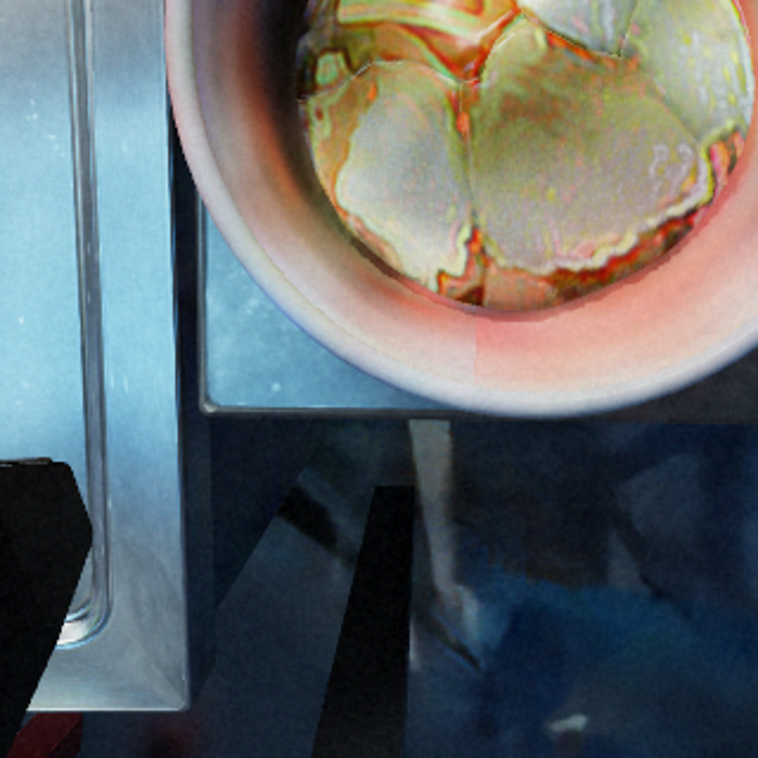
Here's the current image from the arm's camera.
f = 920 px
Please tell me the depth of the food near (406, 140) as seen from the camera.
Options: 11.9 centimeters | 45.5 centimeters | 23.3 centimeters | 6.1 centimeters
23.3 centimeters
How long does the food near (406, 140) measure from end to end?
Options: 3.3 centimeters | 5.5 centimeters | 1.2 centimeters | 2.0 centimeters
5.5 centimeters
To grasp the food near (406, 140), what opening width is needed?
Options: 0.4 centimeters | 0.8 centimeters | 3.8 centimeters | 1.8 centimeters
3.8 centimeters
